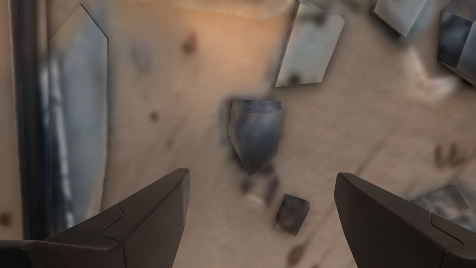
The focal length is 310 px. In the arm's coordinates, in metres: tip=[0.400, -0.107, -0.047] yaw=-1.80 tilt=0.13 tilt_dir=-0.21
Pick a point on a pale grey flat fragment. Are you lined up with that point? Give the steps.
Pale grey flat fragment: pixel (306, 34)
Going straight down, the gripper lands at: (255, 145)
Gap right in the image ~ 0.023 m
Gap up in the image ~ 0.057 m
Image right, in the arm's axes = (cos(yaw), sin(yaw)) = (cos(-1.80), sin(-1.80)) = (-0.227, -0.974)
Image up, in the arm's axes = (-sin(yaw), cos(yaw)) = (0.974, -0.227)
Move = gap right * image right + gap up * image up = 0.023 * (-0.227, -0.974) + 0.057 * (0.974, -0.227) = (0.050, -0.035) m
Goal = tip + move = (0.400, -0.107) + (0.050, -0.035) = (0.450, -0.142) m
Length of the move = sqrt(0.050**2 + (-0.035)**2) = 0.061 m
Lined up (within 0.02 m)? 0.061 >= 0.02, so no
